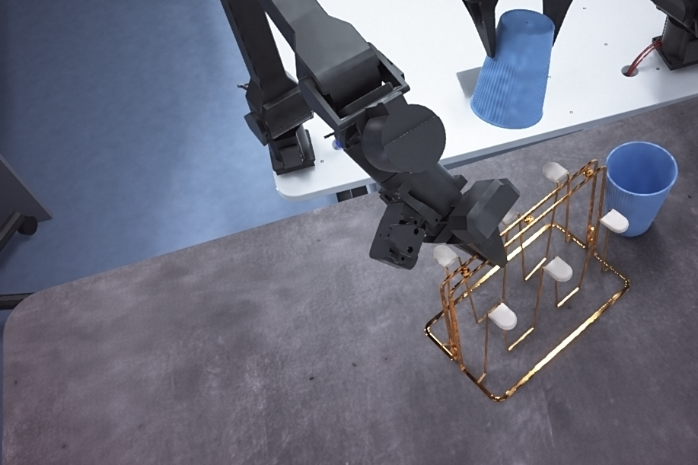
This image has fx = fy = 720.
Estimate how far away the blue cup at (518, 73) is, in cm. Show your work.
True span ≈ 12.8 cm
Edge pixels: (499, 127), (540, 12)
Span in the image = sqrt((540 - 499)^2 + (127 - 12)^2) = 122 px
Distance from the camera = focal length * true span / span in the image = 720 * 12.8 / 122 = 75.5 cm
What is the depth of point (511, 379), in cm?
85.2
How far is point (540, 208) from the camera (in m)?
0.98
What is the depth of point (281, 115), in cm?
95.3
